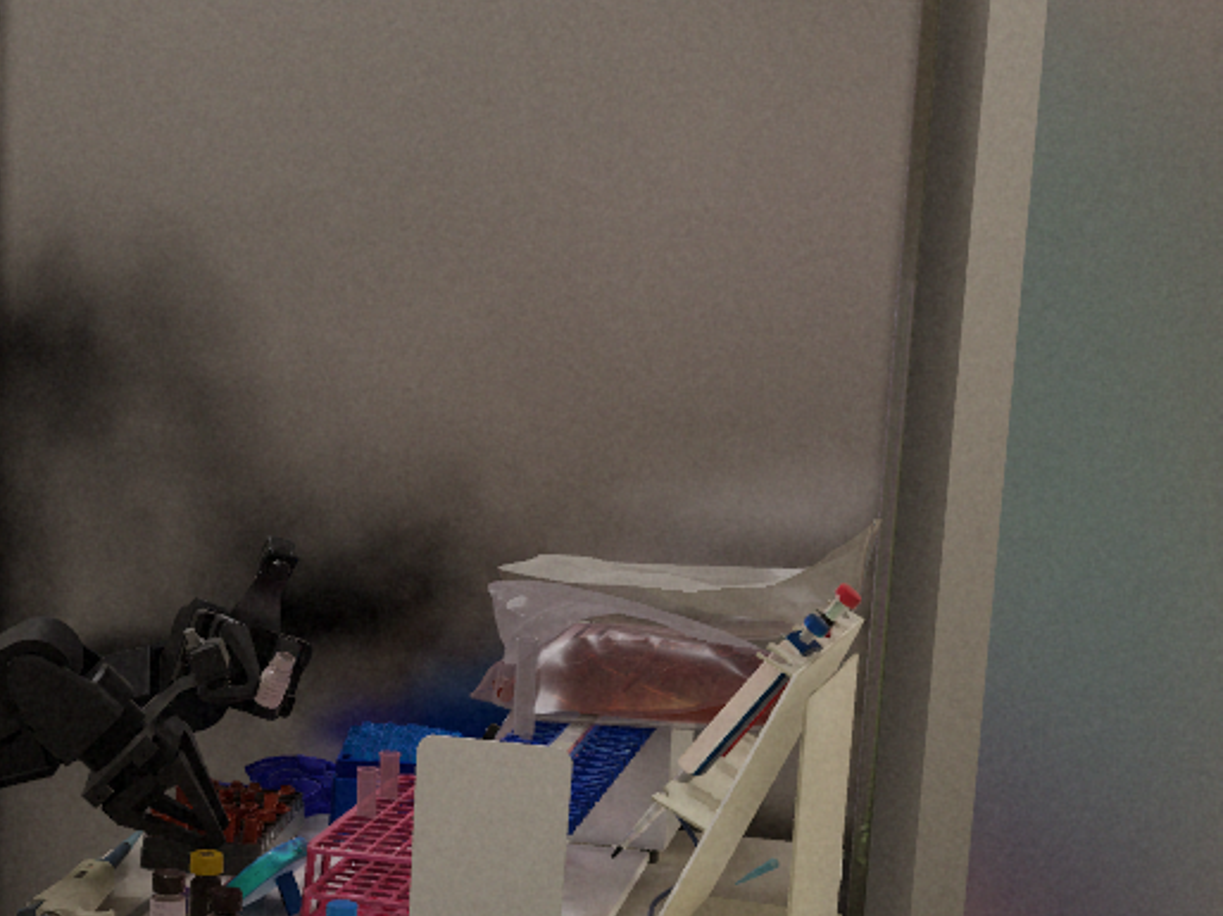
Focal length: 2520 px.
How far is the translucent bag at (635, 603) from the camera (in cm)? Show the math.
True size: about 27.7 cm
Endpoints: (495, 618), (863, 579)
Apparent size = sqrt((863 - 495)^2 + (618 - 579)^2) = 370 px
Distance = focal length * true size / apparent size = 2520 * 27.7 / 370 = 188.7 cm
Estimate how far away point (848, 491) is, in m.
2.09
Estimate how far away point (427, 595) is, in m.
2.20
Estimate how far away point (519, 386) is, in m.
2.15
